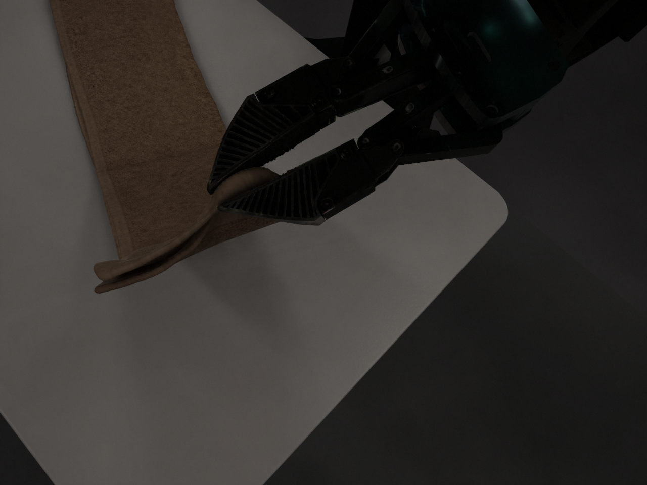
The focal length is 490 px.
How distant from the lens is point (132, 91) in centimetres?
64.5

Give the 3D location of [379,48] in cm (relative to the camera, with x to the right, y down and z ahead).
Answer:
(3.0, -10.3, 26.0)

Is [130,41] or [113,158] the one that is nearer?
[113,158]

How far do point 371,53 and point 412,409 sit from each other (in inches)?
47.17

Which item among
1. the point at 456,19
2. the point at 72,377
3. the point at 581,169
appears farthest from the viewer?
the point at 581,169

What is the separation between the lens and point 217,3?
77.2cm

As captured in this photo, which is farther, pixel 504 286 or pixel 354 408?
pixel 504 286

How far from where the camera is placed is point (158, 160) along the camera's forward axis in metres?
0.59

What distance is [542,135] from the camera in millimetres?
1885

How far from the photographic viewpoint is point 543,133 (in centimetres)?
189.1

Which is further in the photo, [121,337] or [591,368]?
[591,368]

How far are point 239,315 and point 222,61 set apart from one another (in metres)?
0.39

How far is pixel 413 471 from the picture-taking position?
1227 millimetres

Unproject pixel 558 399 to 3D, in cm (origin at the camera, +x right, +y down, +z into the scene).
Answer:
(66.1, 44.1, 138.0)

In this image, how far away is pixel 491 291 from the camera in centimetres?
151.4

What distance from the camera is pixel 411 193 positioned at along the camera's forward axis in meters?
0.65

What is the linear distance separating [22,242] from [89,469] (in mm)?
250

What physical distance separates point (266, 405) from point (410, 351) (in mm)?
950

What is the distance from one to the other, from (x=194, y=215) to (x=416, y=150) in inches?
11.45

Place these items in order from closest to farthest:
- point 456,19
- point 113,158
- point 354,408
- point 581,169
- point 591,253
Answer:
point 456,19 → point 113,158 → point 354,408 → point 591,253 → point 581,169

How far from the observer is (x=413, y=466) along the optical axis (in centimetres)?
123.2

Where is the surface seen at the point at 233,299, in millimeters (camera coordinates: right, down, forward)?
(-99, 62, 537)

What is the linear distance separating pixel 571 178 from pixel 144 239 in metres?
1.74
